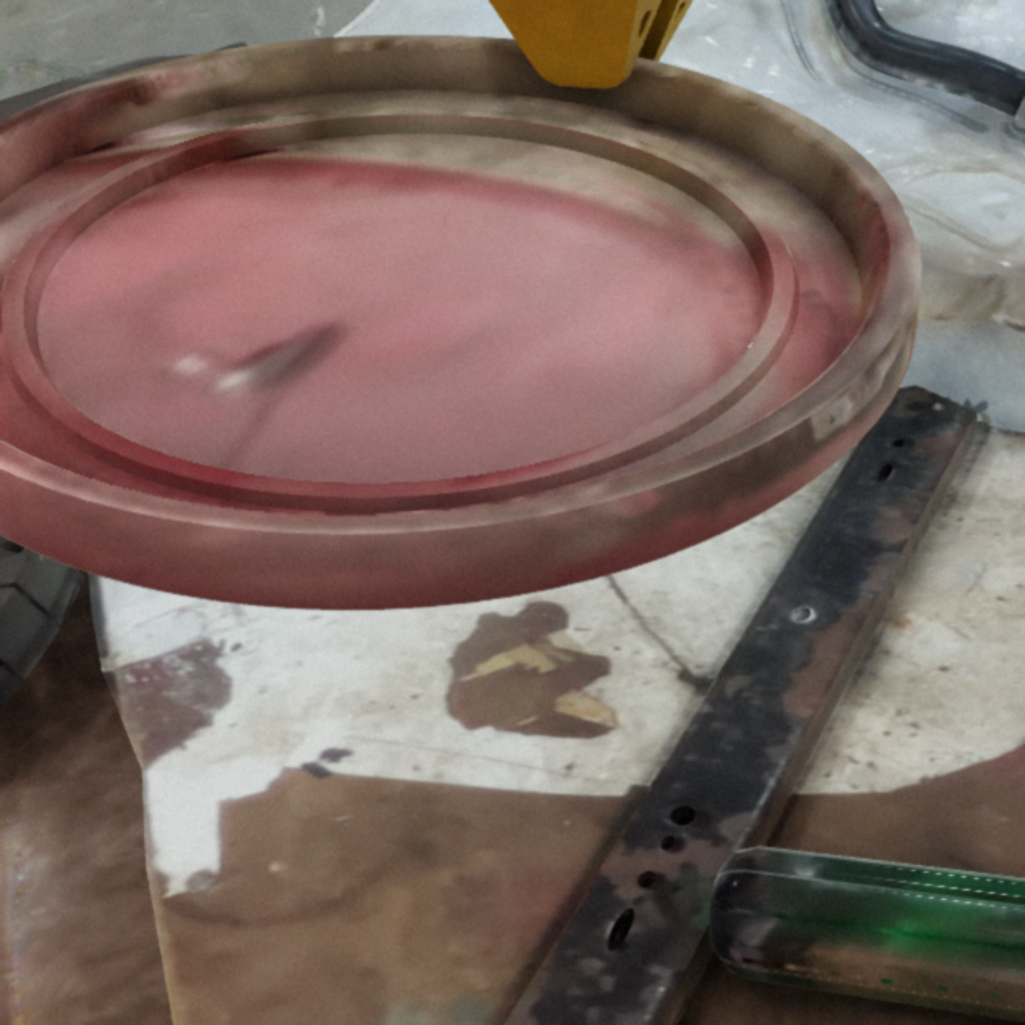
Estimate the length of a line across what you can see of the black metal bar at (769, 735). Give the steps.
Actual size: about 3.0 cm
Opposite edges: (704, 696), (808, 759)
Apparent size = sqrt((808 - 704)^2 + (759 - 696)^2) = 122 px
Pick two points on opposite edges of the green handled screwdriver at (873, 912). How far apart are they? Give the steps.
Actual size: about 2.6 cm
Opposite edges: (862, 997), (880, 860)
Apparent size = sqrt((880 - 862)^2 + (997 - 860)^2) = 138 px
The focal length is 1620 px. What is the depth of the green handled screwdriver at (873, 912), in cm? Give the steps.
Distance from the camera = focal length * actual size / apparent size = 1620 * 2.6 / 138 = 30.5 cm
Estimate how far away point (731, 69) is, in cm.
50.7
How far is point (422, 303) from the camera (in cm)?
23.8
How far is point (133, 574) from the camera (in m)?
0.184
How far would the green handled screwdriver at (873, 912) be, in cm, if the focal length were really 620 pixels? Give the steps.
Distance from the camera = focal length * actual size / apparent size = 620 * 2.6 / 138 = 11.7 cm
